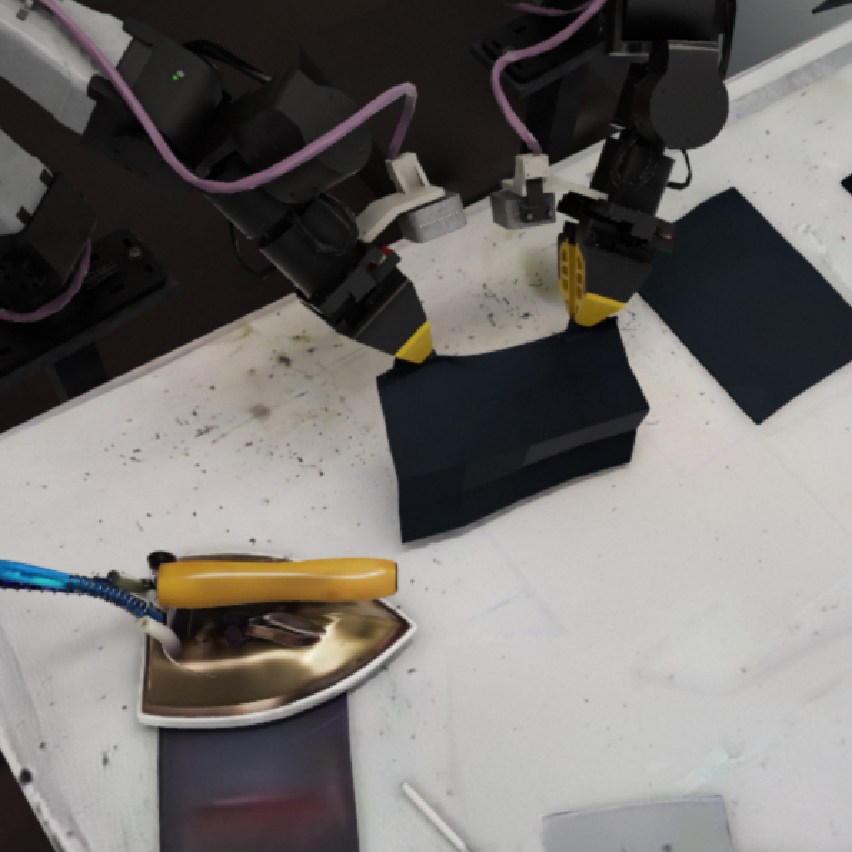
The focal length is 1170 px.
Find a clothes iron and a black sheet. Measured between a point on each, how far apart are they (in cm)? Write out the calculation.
Clothes iron: pixel (199, 671), depth ≈ 85.7 cm
Black sheet: pixel (446, 443), depth ≈ 89.8 cm
Offset across the image ≈ 24.6 cm
Depth offset = 89.8 - 85.7 = 4.1 cm
Total distance = √(offset across the image² + depth offset²) = √(24.6² + 4.1²) = 24.9 cm
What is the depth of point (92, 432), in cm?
98.4
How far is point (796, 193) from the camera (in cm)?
119.1
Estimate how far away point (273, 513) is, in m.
0.970
